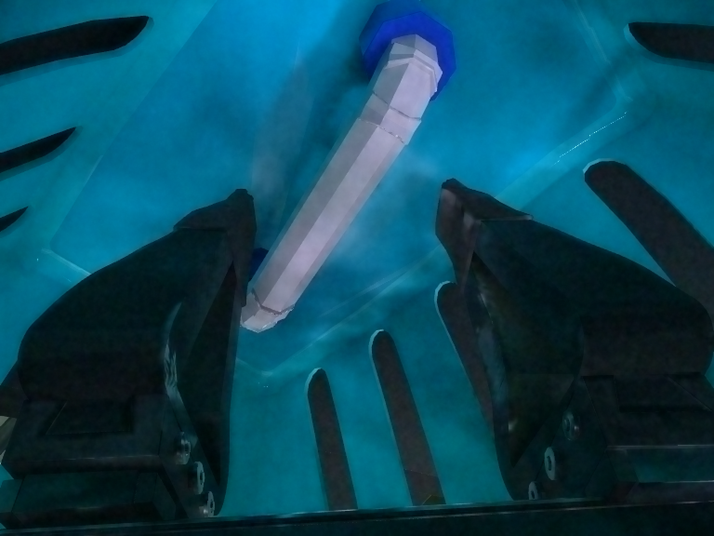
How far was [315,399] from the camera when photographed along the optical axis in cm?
24.2

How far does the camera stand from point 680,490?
7.1 centimetres

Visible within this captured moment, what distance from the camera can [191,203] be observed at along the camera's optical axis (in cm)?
17.2

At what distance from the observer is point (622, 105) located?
162 mm

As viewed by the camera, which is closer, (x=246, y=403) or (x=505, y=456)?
(x=505, y=456)

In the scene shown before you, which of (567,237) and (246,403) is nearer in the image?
(567,237)

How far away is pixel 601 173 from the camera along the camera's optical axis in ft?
0.588

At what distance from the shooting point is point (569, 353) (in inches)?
3.30

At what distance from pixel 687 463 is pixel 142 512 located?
0.237 feet

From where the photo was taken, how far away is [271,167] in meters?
0.164

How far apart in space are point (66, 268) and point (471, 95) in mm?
144

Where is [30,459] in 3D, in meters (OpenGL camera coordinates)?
(-0.043, -0.025, -0.071)

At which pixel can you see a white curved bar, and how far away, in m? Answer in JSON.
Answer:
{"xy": [419, 48], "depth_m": 0.126}

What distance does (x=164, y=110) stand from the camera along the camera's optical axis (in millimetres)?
153

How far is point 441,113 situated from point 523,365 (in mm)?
81

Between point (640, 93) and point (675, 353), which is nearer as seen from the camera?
point (675, 353)

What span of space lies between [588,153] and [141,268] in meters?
0.136

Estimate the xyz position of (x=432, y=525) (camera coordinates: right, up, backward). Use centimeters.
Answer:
(1.0, -3.2, -6.8)
